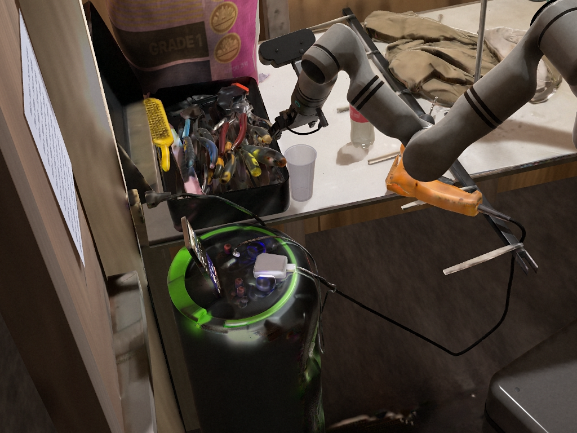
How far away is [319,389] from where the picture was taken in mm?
1706

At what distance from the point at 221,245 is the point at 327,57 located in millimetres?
463

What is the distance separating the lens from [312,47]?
1.283 meters

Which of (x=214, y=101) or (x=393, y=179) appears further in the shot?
(x=214, y=101)

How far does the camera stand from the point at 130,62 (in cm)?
180.0

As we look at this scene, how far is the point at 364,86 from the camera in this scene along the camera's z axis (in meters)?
1.272

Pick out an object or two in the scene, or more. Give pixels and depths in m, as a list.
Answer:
- long grey metal rod (478,54): 1.746 m
- phone (203,258): 1.470 m
- orange power drill (430,194): 1.610 m

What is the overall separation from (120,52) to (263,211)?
17.62 inches

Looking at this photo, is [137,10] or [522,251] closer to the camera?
[522,251]

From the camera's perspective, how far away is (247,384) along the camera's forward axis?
1.544 meters

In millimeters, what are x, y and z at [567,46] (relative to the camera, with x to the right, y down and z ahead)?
(377, -230, 1165)

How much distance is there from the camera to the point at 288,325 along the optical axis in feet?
4.802

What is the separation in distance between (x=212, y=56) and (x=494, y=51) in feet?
2.066

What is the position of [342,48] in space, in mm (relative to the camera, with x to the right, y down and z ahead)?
(81, -249, 1278)

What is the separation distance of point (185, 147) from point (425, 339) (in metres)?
0.706

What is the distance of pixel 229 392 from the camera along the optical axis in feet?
5.101

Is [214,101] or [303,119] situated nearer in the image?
[303,119]

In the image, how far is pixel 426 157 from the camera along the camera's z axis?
4.061ft
